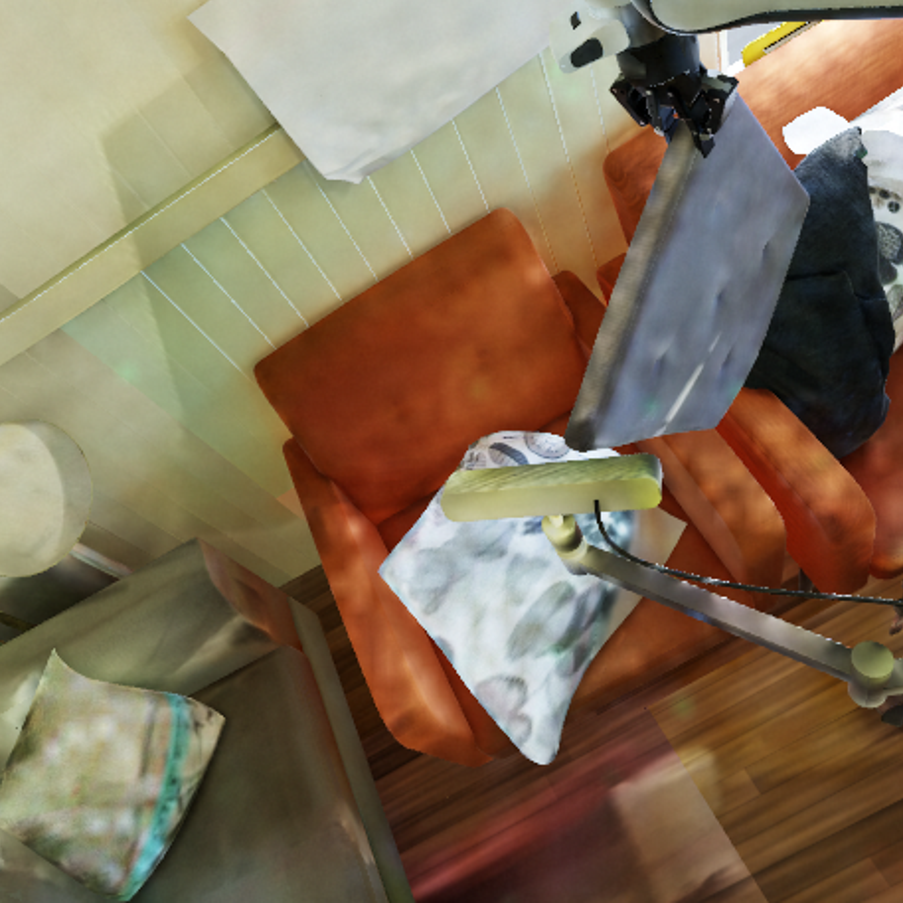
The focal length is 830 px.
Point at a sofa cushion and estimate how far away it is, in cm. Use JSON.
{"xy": [70, 801], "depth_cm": 156.8}
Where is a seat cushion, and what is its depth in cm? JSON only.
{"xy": [666, 378], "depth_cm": 103.8}
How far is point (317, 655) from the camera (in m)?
1.946
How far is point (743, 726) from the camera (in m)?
1.771
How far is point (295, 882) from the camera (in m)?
1.553
